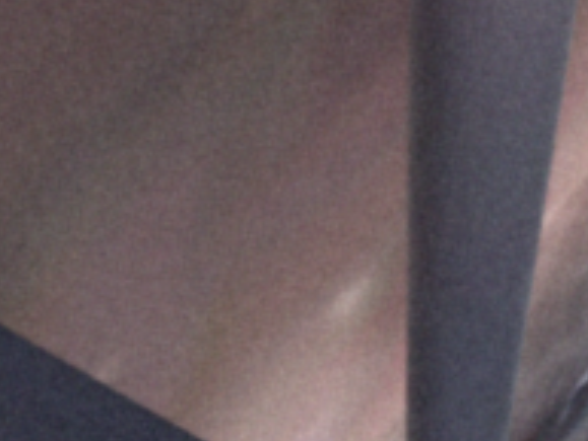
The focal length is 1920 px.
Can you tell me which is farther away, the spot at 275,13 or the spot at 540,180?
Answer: I think the spot at 275,13.
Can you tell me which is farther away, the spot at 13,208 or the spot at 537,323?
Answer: I think the spot at 537,323.
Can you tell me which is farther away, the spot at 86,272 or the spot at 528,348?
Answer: I think the spot at 528,348.
